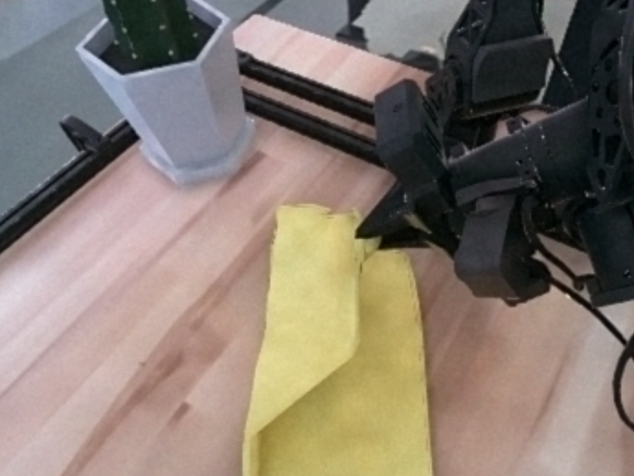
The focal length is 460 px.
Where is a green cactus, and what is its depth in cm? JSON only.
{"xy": [153, 79], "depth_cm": 40.5}
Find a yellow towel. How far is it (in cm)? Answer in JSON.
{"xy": [322, 416], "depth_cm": 37.4}
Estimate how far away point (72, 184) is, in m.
0.513
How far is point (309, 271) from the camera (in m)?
0.363
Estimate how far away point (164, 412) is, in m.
0.389
